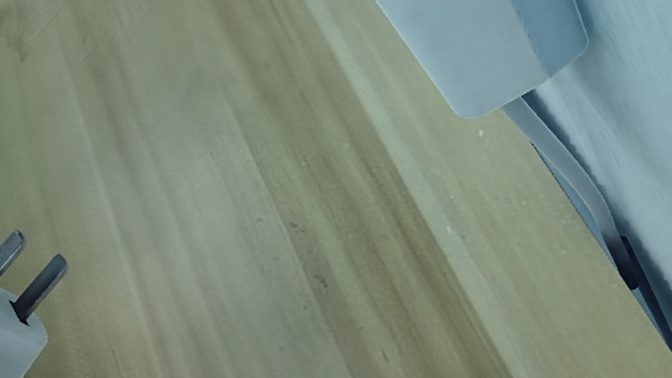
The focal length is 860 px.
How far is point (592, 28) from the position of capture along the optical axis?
6.00 inches

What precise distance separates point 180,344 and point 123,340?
0.03 m

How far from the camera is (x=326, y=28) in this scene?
1.366 feet

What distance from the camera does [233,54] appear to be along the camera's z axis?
1.432ft

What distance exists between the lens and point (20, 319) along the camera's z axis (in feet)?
0.62

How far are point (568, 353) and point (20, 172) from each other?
310mm

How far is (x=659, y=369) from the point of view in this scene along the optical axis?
30.2 cm

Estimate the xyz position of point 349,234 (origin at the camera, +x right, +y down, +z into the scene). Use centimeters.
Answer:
(0.6, 2.0, 37.3)

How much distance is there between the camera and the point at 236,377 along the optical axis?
1.225 feet

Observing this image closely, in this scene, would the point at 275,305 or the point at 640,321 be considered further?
the point at 275,305

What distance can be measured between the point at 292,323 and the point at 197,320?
4.9 centimetres

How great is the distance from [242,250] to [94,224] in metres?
0.09

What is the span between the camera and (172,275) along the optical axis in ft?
1.33

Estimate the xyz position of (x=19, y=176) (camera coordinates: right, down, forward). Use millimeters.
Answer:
(-174, -7, 473)

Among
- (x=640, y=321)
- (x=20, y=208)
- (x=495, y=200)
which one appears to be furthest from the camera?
(x=20, y=208)

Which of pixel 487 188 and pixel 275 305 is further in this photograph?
pixel 275 305

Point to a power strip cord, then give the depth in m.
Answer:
[572, 175], 0.276 m

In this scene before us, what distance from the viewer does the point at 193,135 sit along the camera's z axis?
430 millimetres
